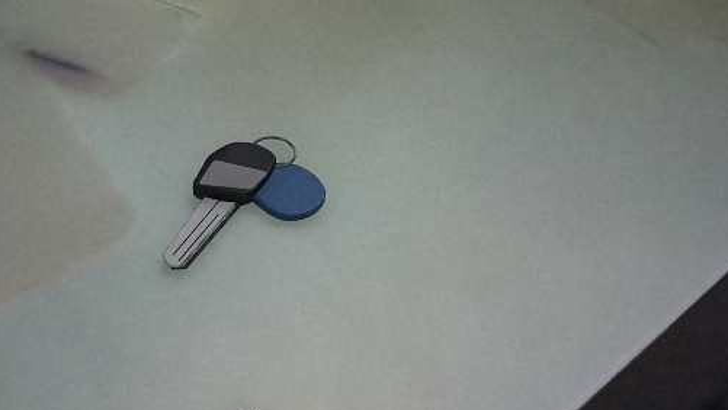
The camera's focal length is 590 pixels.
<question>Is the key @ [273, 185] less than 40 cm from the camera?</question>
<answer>Yes.</answer>
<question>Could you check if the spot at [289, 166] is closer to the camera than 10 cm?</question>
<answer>No.</answer>
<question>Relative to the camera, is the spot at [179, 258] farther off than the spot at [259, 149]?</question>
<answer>No.</answer>
